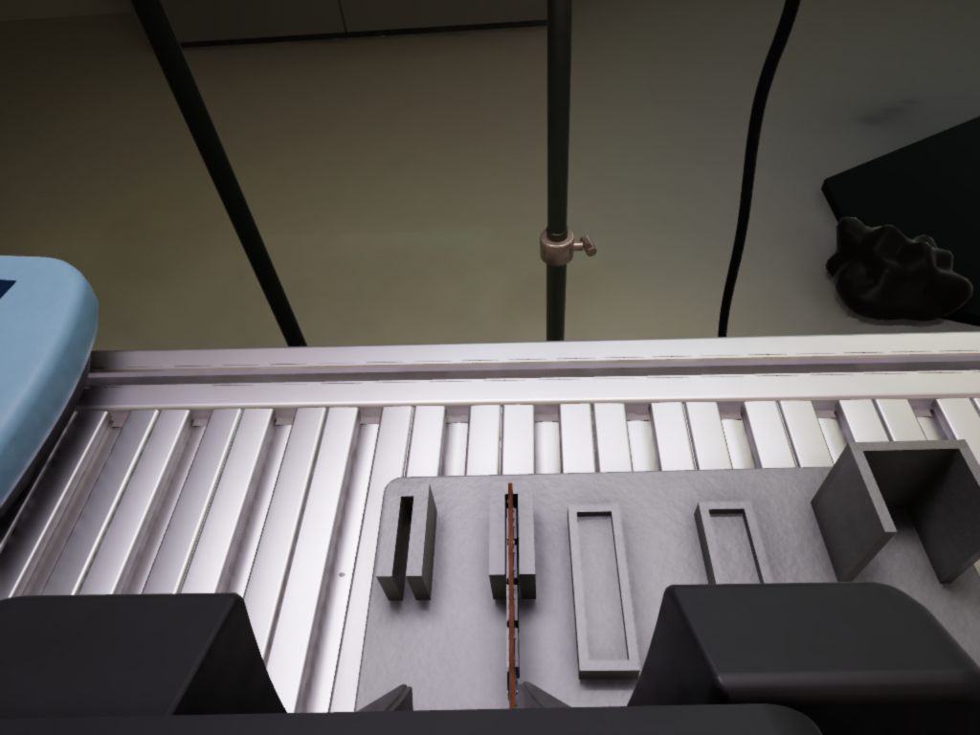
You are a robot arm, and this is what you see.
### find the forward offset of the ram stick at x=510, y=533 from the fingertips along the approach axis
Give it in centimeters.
Looks like 6.3cm.

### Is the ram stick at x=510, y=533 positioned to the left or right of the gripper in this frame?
From what I can see, right.

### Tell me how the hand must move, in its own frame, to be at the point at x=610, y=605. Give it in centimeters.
It's 4.8cm right, 2.9cm down and 5.9cm forward.

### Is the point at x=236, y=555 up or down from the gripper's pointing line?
Move the gripper down.

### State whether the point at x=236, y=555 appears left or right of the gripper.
That's left.

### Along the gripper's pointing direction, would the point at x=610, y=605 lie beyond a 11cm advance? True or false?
False

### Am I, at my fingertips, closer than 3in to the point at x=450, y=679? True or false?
True

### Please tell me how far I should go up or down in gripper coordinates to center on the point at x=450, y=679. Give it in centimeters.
Go 4.6cm down.

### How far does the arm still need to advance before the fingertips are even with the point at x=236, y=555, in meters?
0.106m from the fingertips.

